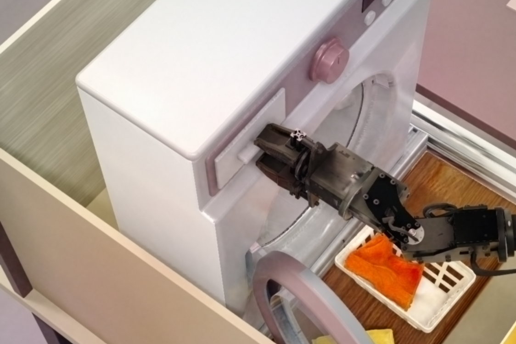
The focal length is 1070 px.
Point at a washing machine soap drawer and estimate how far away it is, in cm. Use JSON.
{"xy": [242, 148], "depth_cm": 97.9}
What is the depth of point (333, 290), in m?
1.38
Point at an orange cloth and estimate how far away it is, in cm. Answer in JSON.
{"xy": [372, 262], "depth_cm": 135.8}
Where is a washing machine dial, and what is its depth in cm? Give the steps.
Pixel: (325, 70)
Edges: (317, 82), (341, 41)
Apparent size = √((341 − 317)² + (82 − 41)²) = 48 px
Physical size ≈ 4.7 cm
Depth = focal length × physical size ÷ apparent size = 1070 × 4.7 ÷ 48 = 104.8 cm
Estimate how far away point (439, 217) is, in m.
0.92
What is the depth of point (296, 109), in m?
1.06
